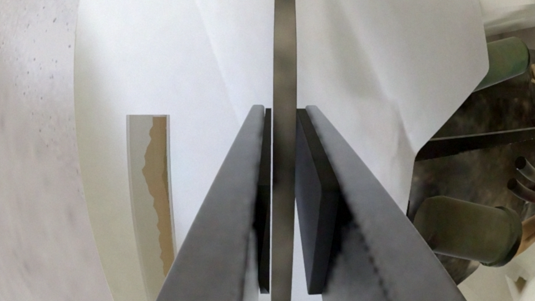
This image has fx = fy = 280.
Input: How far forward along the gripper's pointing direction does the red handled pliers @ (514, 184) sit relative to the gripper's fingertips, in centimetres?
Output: 7.6 centimetres
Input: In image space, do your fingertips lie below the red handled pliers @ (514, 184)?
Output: no
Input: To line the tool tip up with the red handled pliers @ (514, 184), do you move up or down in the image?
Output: down
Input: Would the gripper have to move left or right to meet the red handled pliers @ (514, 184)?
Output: right
